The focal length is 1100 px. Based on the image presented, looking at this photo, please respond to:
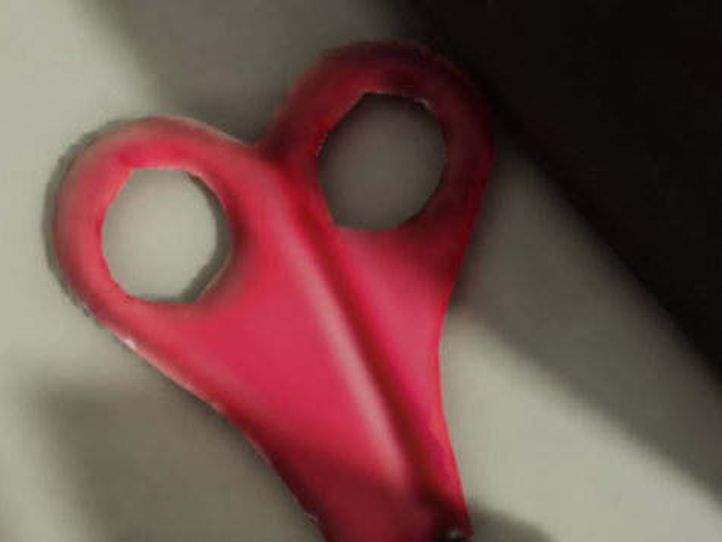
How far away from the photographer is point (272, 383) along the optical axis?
0.132 m

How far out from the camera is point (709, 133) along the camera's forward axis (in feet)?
0.353

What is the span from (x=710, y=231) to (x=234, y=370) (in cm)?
5.6

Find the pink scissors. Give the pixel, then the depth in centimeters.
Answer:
(342, 414), 13.1 centimeters

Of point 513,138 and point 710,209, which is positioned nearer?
point 710,209

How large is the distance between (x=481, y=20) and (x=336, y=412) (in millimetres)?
50

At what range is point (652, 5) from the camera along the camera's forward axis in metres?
0.103

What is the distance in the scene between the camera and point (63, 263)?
13.6cm

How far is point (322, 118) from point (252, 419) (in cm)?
4.0

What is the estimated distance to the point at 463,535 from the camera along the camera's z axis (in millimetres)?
127

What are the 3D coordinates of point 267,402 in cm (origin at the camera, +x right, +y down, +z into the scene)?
(-1.1, 1.6, 13.1)

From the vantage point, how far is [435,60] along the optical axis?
0.482 feet

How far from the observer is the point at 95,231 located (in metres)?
0.138

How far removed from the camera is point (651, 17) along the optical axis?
104 millimetres

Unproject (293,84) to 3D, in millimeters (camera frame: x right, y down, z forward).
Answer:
(-9, -25, 146)

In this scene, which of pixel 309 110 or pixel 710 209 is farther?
pixel 309 110

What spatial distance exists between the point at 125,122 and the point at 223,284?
26mm
